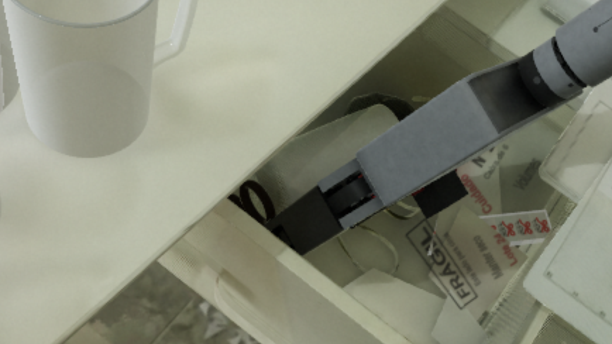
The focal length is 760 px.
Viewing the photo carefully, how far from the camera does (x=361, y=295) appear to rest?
74.4cm

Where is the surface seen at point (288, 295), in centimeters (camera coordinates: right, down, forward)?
(-1.4, 10.1, 62.8)

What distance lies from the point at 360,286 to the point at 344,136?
15.0cm

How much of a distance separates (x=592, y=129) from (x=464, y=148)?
0.247 metres

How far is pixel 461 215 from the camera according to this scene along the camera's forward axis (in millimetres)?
803

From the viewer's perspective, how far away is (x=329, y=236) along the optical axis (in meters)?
0.593

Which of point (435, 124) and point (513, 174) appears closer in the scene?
point (435, 124)

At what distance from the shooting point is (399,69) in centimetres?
88.8

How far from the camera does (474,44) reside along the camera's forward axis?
35.71 inches

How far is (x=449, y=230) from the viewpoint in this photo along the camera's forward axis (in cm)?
79.9

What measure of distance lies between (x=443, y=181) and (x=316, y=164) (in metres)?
0.172

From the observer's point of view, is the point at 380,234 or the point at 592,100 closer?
the point at 592,100

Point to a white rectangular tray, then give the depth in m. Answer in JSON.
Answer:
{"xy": [591, 267], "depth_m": 0.611}

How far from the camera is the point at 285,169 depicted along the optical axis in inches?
28.81

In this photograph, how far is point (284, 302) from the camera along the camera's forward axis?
0.645m

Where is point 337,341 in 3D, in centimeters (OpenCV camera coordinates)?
(2.6, 14.1, 63.2)

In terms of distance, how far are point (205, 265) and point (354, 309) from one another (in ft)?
0.585

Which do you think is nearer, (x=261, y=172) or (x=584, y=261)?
(x=584, y=261)
